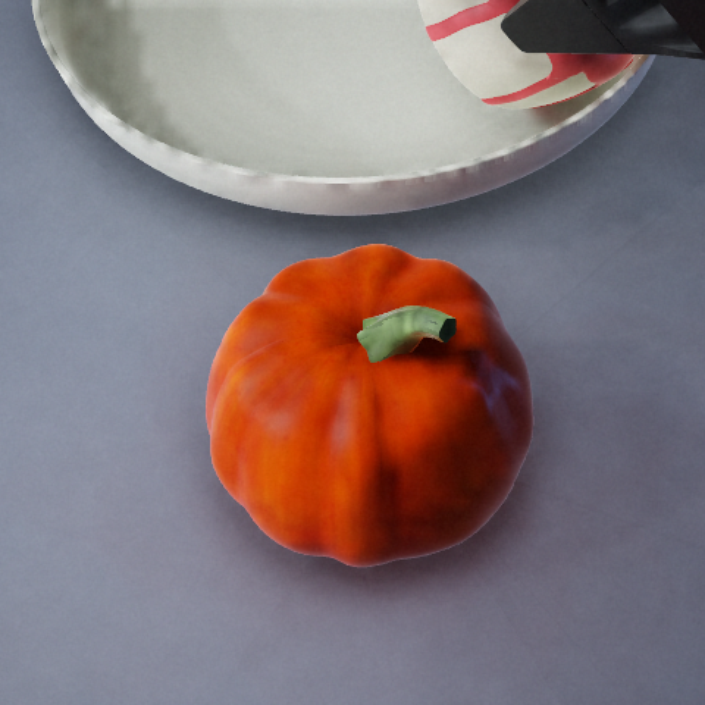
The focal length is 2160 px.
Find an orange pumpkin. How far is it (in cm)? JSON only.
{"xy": [357, 441], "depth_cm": 49.3}
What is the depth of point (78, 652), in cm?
52.2
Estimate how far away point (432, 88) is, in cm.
64.4
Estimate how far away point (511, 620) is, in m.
0.524
